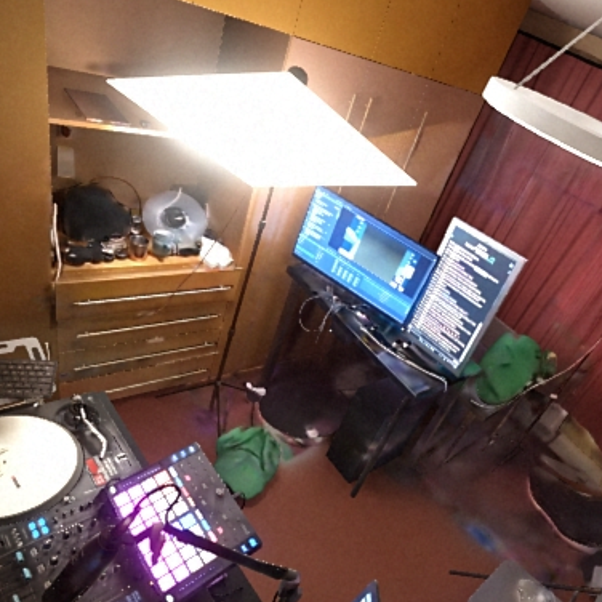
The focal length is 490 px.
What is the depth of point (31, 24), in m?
1.408
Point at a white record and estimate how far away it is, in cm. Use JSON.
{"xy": [37, 458], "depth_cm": 123.0}
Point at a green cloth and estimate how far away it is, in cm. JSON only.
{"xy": [244, 452], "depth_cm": 247.6}
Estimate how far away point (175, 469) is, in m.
1.236
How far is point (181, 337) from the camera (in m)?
2.553
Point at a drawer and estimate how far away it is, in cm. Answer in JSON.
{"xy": [93, 333], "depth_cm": 218.0}
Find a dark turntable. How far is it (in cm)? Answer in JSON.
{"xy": [87, 429], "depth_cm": 136.0}
